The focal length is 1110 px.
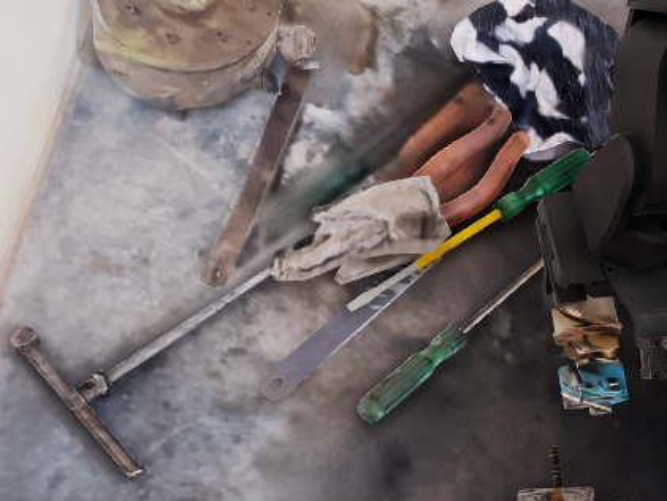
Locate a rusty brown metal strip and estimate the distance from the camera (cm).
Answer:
[219,268], 84.6 cm

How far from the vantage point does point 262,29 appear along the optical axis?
2.901 feet

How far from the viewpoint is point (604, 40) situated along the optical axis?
0.95 metres

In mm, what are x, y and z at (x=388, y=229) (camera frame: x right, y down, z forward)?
(42, -16, 846)

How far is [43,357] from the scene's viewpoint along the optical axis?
2.561ft

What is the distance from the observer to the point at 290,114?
0.92m

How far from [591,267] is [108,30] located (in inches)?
16.30

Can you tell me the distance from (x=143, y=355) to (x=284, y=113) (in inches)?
9.76

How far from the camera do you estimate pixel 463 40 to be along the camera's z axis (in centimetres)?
95.6

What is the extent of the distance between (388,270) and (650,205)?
0.27m

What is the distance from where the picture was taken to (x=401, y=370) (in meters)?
0.81

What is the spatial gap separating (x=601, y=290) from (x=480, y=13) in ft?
1.08

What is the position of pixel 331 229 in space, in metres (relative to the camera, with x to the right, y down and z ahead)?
(-0.001, -0.016, 0.858)

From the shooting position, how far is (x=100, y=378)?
0.78m

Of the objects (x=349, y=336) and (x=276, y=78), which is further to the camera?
(x=276, y=78)

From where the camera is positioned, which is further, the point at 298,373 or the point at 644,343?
the point at 298,373

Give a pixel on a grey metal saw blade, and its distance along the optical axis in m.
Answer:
(300, 363), 0.817 m

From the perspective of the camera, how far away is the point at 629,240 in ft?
2.22

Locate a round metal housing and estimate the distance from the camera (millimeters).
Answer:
(152, 7), 879 millimeters

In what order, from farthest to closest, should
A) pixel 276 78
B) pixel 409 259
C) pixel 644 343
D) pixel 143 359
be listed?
pixel 276 78 → pixel 409 259 → pixel 143 359 → pixel 644 343
